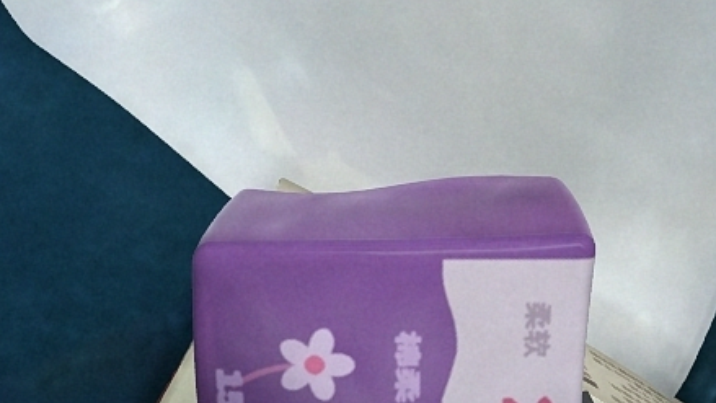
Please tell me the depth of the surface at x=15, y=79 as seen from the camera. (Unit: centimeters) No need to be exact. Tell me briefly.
25 centimeters or so.
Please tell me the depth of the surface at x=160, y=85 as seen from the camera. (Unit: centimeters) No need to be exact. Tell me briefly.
25 centimeters or so.
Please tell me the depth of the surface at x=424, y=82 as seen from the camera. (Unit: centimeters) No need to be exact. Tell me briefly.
25 centimeters or so.
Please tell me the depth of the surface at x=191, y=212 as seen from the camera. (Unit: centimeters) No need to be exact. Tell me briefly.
26 centimeters or so.
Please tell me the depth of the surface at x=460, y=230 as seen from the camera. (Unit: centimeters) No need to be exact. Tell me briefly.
15 centimeters or so.
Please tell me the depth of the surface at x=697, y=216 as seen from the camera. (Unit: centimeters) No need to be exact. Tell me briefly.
25 centimeters or so.
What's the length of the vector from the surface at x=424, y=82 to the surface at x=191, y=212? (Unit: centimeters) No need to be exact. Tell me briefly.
Just about 8 centimeters.
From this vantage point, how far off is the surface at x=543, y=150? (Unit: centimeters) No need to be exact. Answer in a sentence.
It's 25 centimeters away.
